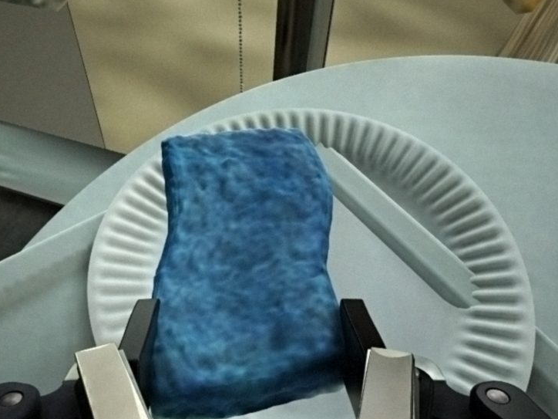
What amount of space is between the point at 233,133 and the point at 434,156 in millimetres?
154

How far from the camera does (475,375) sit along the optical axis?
24.4 centimetres

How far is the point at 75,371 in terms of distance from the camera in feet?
0.429

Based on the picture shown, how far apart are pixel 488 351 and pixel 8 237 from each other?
4.457 ft

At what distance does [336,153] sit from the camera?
327mm

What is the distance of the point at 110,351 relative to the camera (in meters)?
0.117

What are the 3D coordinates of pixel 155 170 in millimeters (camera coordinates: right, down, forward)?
(-73, -23, 304)

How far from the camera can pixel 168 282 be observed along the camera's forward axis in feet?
0.562

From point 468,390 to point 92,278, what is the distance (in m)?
0.183

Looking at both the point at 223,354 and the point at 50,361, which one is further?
the point at 50,361

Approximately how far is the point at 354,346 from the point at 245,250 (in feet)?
0.179

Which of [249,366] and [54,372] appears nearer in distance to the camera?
[249,366]

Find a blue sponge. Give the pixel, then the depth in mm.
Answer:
(267, 231), 190 mm

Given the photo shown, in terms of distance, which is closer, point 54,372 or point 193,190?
point 193,190

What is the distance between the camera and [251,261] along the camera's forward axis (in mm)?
182

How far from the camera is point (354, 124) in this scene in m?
0.338

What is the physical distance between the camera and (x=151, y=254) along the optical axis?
0.275m

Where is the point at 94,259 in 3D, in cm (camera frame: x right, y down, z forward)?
(-9.5, 2.6, 26.3)
